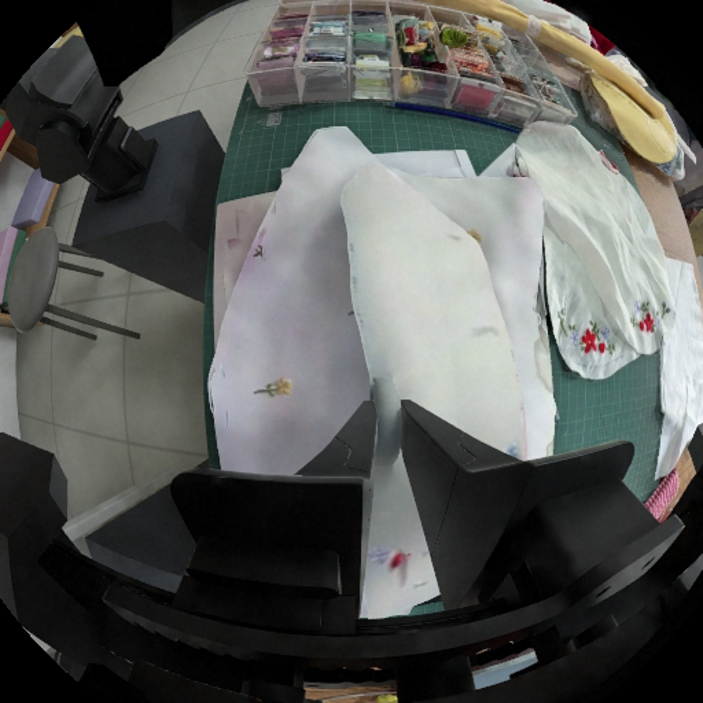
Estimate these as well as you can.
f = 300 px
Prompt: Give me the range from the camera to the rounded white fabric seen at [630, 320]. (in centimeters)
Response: ~18.6 cm

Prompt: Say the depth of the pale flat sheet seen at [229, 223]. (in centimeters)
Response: ~18.8 cm

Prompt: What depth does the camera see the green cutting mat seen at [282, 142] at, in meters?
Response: ~0.195 m

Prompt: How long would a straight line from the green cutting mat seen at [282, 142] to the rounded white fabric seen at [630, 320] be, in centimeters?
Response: ~34.6 cm

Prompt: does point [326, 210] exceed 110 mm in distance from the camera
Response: Yes

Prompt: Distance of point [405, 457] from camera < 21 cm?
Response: Yes

